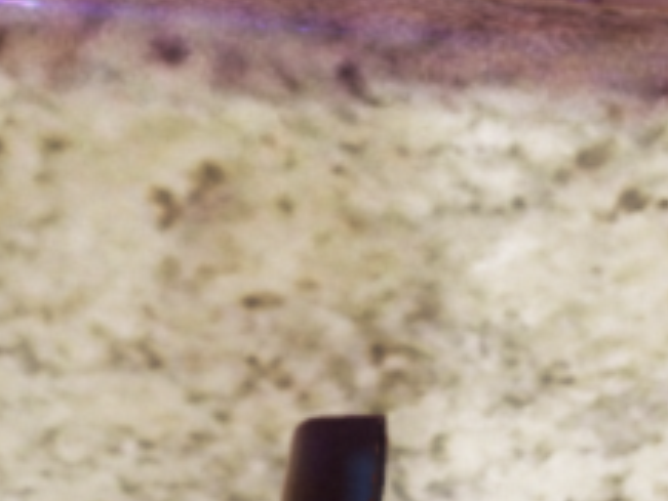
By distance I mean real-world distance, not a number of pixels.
[INFO] distance point column 109, row 401 to point column 241, row 213: 57 mm.
[INFO] distance point column 549, row 407 to point column 463, row 192: 62 mm.
[INFO] sensor-to-point column 241, row 213 distance: 418 mm.
[INFO] point column 109, row 401 depth estimate: 444 mm.
